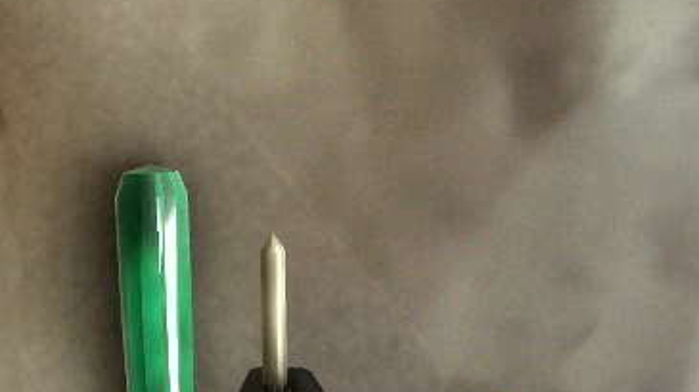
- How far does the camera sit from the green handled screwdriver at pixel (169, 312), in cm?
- Approx. 13.3 centimeters.
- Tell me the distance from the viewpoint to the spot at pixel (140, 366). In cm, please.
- Approx. 13.2 centimeters.
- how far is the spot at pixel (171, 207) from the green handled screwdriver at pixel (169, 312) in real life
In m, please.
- Approx. 0.026 meters.
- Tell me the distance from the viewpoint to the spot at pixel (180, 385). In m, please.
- Approx. 0.135 meters.
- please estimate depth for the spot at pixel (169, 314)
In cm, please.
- Approx. 13.3 centimeters.
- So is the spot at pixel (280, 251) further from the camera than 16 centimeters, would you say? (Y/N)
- N.
